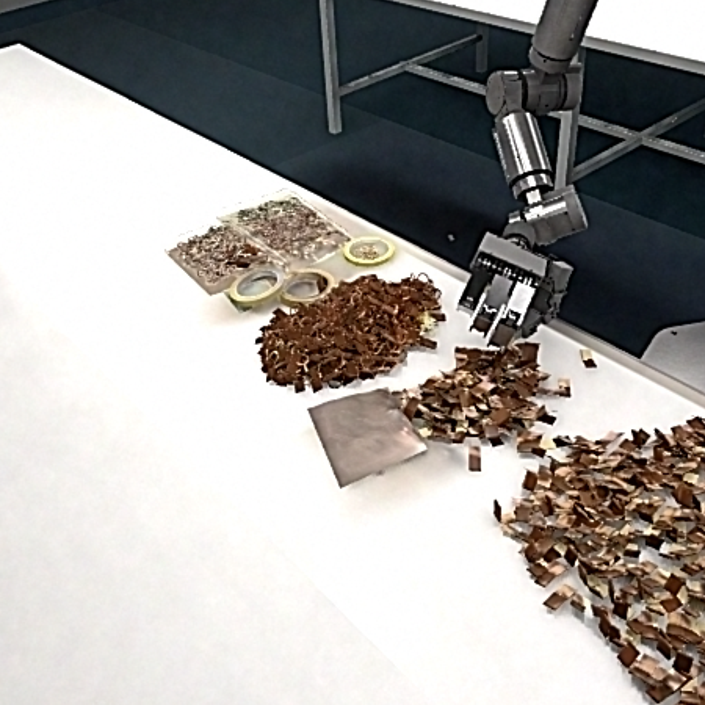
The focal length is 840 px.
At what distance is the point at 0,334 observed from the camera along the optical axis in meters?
1.390

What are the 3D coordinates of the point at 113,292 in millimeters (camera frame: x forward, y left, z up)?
(1473, 424, 107)

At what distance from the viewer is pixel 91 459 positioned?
1.149 meters

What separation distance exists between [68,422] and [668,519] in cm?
80.7

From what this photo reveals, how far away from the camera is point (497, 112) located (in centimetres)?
144.7

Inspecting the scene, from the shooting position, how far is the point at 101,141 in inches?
78.60

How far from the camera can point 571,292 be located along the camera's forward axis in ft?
8.769

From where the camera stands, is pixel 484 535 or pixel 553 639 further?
pixel 484 535

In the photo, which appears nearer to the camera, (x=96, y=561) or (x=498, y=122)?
(x=96, y=561)

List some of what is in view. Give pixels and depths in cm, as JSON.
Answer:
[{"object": "greyish-brown bag", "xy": [376, 426], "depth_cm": 114.1}]

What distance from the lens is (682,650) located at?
2.947 ft

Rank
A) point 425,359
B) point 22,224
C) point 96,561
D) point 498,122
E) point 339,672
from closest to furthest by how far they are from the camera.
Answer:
point 339,672 < point 96,561 < point 425,359 < point 498,122 < point 22,224

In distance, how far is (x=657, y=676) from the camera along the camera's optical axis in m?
0.875

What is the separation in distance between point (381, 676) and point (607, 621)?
0.779 feet

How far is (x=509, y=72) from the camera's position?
1427 mm

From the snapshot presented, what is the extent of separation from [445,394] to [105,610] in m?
0.529

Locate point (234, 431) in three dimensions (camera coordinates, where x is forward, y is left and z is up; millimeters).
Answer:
(1179, 166, -110)

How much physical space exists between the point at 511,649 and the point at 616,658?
0.104m
